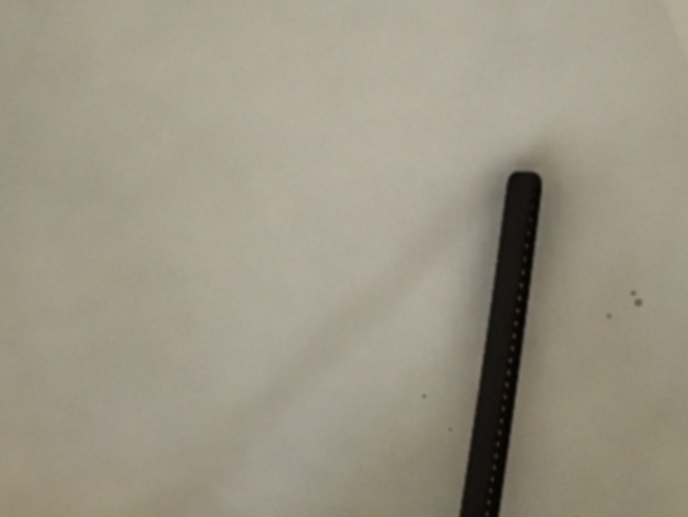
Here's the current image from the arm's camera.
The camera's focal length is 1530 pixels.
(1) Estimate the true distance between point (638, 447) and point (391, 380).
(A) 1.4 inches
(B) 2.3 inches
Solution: (B) 2.3 inches
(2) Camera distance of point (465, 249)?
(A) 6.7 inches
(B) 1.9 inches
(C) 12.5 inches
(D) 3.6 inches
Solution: (C) 12.5 inches
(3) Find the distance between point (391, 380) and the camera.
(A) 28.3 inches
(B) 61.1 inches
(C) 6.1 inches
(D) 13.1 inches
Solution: (D) 13.1 inches
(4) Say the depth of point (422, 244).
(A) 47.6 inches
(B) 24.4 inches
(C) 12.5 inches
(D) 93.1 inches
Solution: (C) 12.5 inches
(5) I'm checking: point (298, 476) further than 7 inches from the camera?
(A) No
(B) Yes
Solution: (B) Yes
